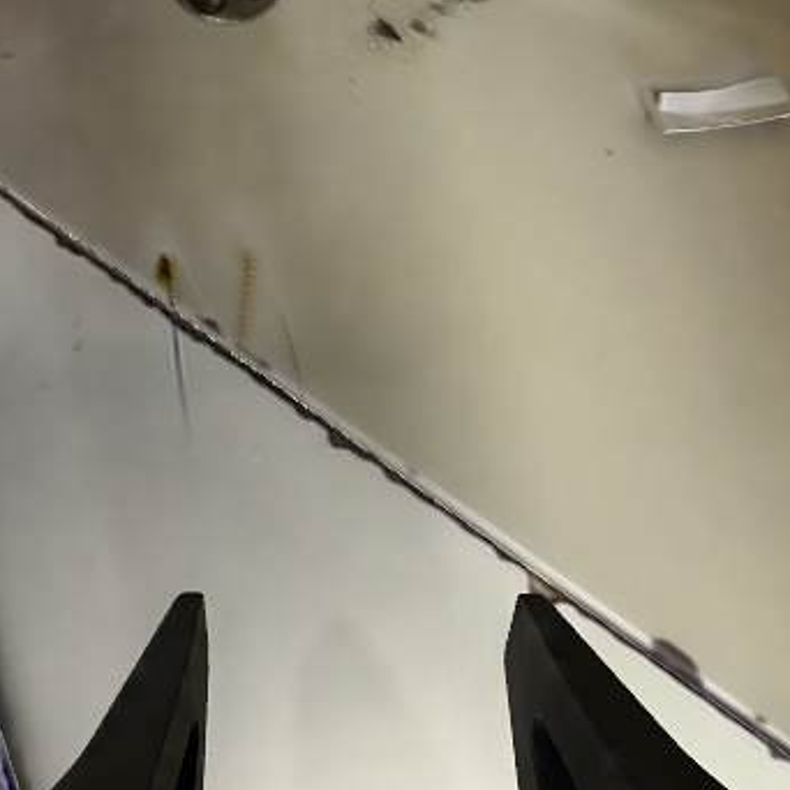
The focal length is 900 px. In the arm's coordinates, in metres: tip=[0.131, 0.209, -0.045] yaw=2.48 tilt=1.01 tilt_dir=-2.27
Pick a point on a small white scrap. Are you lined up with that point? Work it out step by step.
Small white scrap: at (712, 109)
Going straight down, the gripper lands at: (328, 646)
Offset right in the picture ~ 0.084 m
Offset up in the picture ~ 0.114 m
Picture right, in the arm's axes = (cos(yaw), sin(yaw)) = (cos(2.48), sin(2.48)) = (-0.789, 0.614)
Picture up, in the arm's axes = (-sin(yaw), cos(yaw)) = (-0.614, -0.789)
Move = offset right * picture right + offset up * picture up = 0.084 * (-0.789, 0.614) + 0.114 * (-0.614, -0.789) = (-0.136, -0.038) m
Goal = tip + move = (0.131, 0.209) + (-0.136, -0.038) = (-0.005, 0.171) m
Distance to move = sqrt((-0.136)**2 + (-0.038)**2) = 0.141 m
Lined up (within 0.02 m)? 0.141 >= 0.02, so no
